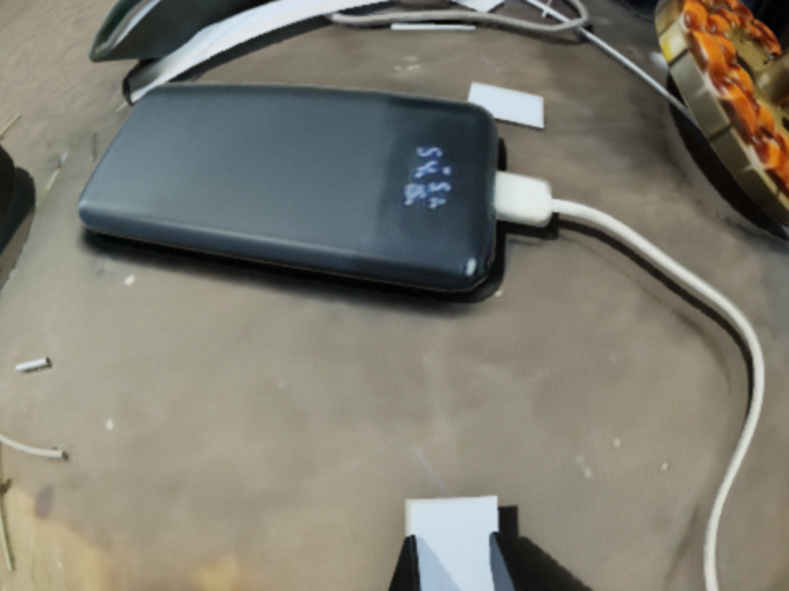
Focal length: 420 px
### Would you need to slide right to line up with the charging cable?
Yep

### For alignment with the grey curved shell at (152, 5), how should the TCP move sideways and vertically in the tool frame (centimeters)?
Left: 11.1 centimetres, up: 14.7 centimetres

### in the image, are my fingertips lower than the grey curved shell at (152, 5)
Yep

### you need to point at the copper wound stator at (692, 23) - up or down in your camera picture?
Up

